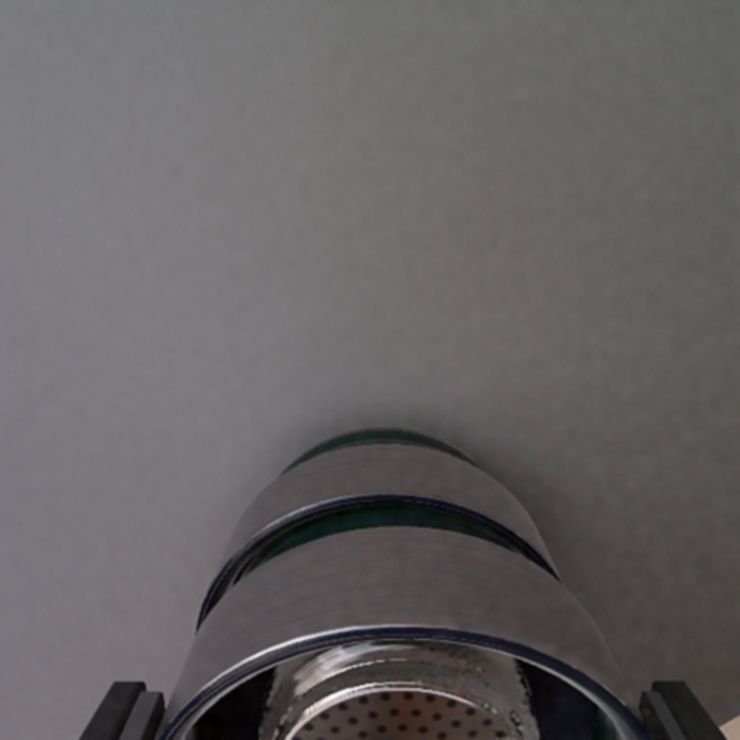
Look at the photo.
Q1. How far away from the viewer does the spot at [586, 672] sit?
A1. roughly 6.4 cm

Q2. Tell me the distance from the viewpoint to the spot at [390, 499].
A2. roughly 8.9 cm

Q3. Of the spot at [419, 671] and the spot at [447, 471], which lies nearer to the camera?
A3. the spot at [419, 671]

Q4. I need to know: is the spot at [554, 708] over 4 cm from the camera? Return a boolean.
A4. true

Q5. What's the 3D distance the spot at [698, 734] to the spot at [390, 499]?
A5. roughly 5.0 cm

